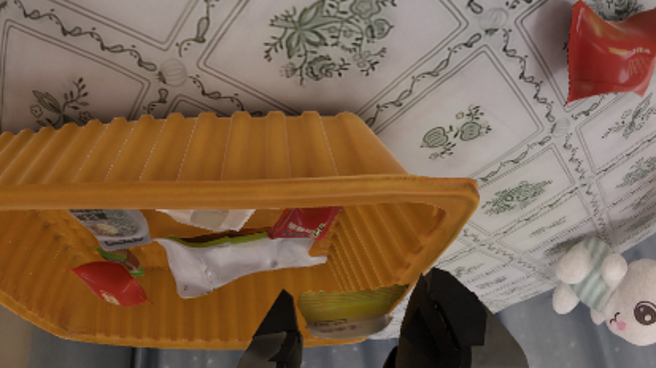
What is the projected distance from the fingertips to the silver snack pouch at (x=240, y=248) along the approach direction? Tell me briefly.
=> Approximately 8.8 centimetres.
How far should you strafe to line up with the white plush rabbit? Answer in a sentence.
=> My estimate is 28.9 centimetres to the right.
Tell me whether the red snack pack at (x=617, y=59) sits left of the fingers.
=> no
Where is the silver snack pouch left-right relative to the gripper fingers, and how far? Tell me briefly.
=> Best guess: 5.9 centimetres to the left.
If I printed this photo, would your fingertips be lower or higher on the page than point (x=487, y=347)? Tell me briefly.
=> The fingertips are higher in the photo.
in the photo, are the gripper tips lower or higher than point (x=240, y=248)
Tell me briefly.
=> In the photo, the gripper tips appear lower than point (x=240, y=248).
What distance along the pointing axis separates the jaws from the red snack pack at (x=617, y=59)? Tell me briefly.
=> Roughly 3.9 centimetres.
